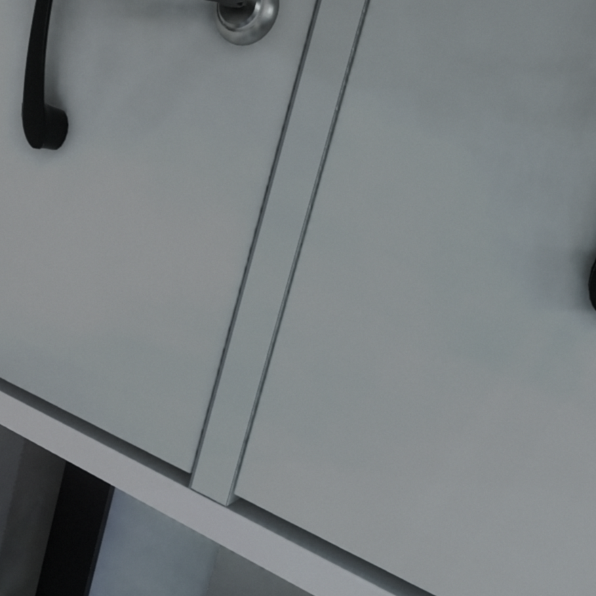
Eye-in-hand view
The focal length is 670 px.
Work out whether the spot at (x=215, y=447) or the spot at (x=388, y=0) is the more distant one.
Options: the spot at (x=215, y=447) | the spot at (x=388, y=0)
the spot at (x=215, y=447)
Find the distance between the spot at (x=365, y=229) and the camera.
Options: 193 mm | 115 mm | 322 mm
193 mm
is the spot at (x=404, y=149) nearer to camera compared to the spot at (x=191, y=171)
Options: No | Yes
Yes
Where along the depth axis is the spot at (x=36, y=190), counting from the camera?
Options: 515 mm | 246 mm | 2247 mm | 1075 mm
246 mm
